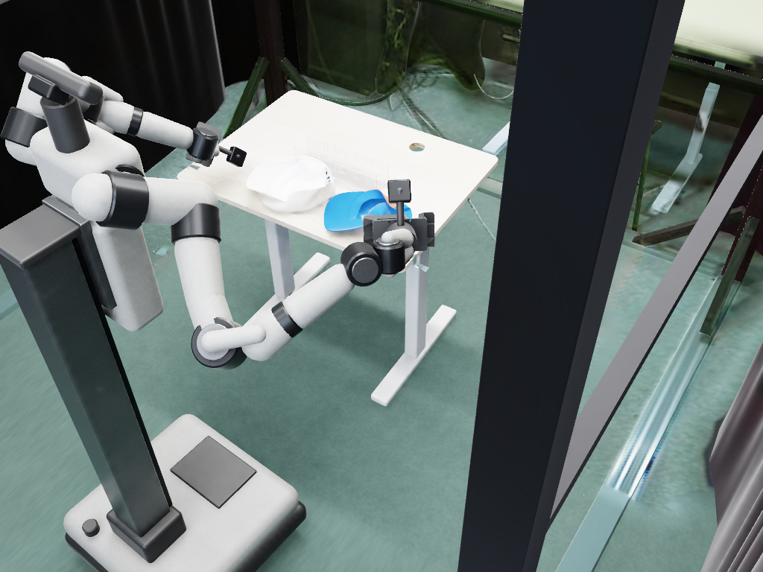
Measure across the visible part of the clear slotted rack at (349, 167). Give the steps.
Real span ≈ 9.6 cm
Edges: (339, 180), (350, 149)
Span in the image = √((350 - 339)² + (180 - 149)²) = 33 px
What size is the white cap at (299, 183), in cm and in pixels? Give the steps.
Real span ≈ 21.5 cm
Edges: (258, 192), (332, 176)
Span in the image = √((332 - 258)² + (192 - 176)²) = 76 px
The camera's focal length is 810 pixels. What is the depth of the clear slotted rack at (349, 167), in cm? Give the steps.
Depth = focal length · real span / span in the image = 810 · 9.6 / 33 = 235.6 cm
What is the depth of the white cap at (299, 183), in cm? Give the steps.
Depth = focal length · real span / span in the image = 810 · 21.5 / 76 = 229.1 cm
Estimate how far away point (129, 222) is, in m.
1.352
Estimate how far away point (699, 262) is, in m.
1.518
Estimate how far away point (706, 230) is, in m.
1.563
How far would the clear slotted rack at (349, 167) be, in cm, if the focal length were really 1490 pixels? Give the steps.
Depth = focal length · real span / span in the image = 1490 · 9.6 / 33 = 433.5 cm
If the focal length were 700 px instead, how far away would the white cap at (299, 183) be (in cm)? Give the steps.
Depth = focal length · real span / span in the image = 700 · 21.5 / 76 = 198.0 cm
